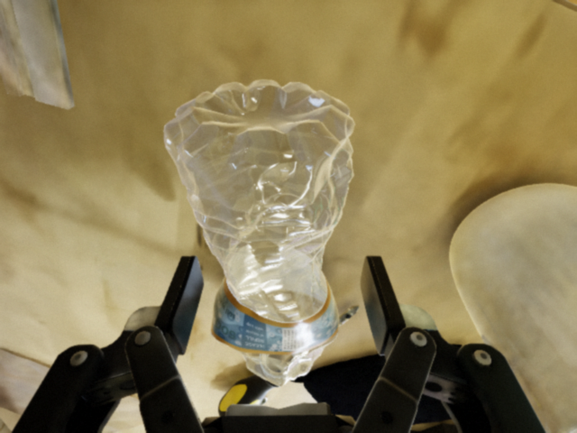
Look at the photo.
sensor-to-clear bottle at <247, 153> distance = 7.7 cm
depth of the point at <32, 110> = 13.0 cm
the point at <70, 202> camera distance = 16.1 cm
the point at <235, 302> or the point at <359, 112> farther away = the point at <235, 302>
camera range to the point at <283, 75> = 12.1 cm
the point at <61, 197> z-depth = 15.9 cm
the point at <568, 150> observed depth = 14.2 cm
distance from the point at <568, 150> to the clear bottle at <247, 153> = 15.9 cm
